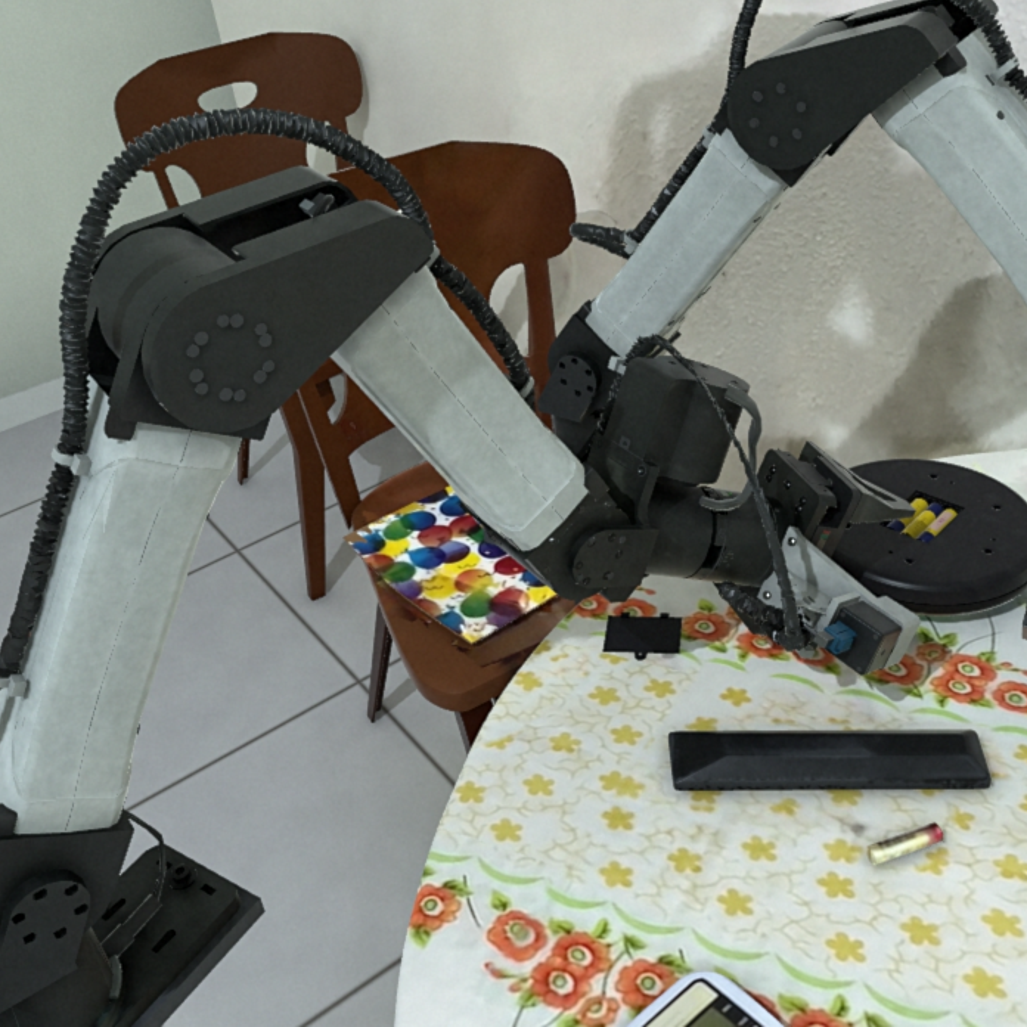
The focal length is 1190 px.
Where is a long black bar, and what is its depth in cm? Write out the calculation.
Location: (896, 754)
Edge pixels: (669, 761), (985, 758)
Size in the image = sqrt((985 - 669)^2 + (761 - 758)^2) = 316 px
Physical size: about 17.5 cm
Distance = focal length * physical size / size in the image = 1190 * 17.5 / 316 = 65.9 cm
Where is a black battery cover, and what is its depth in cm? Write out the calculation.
Location: (661, 627)
Edge pixels: (604, 636), (681, 636)
Size in the image = 681 - 604 = 77 px
Physical size: about 5.1 cm
Distance = focal length * physical size / size in the image = 1190 * 5.1 / 77 = 78.8 cm
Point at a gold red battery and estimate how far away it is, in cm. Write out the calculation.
Location: (899, 843)
Edge pixels: (867, 856), (941, 830)
Size in the image = sqrt((941 - 867)^2 + (856 - 830)^2) = 78 px
Physical size: about 4.3 cm
Distance = focal length * physical size / size in the image = 1190 * 4.3 / 78 = 65.6 cm
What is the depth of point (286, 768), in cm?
167.2
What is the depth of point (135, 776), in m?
1.69
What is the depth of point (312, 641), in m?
1.89
